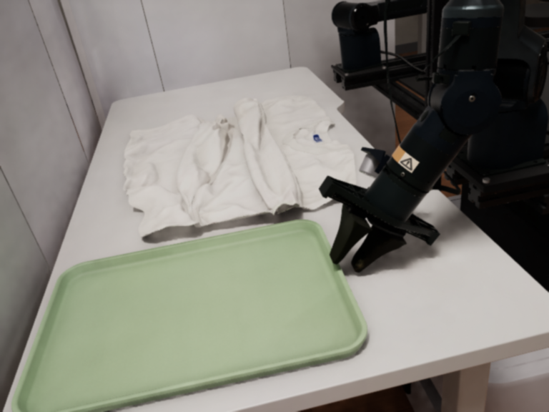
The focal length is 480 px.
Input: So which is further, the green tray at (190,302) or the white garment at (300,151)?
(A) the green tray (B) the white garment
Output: B
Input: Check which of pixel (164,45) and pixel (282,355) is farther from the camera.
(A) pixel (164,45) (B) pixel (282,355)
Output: A
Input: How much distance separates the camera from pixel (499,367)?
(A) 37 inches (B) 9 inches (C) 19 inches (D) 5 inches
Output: A
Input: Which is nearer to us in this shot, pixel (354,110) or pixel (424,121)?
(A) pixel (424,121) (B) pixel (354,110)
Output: A
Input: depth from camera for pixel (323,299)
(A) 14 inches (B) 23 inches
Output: B
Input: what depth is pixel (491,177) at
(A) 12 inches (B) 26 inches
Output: B
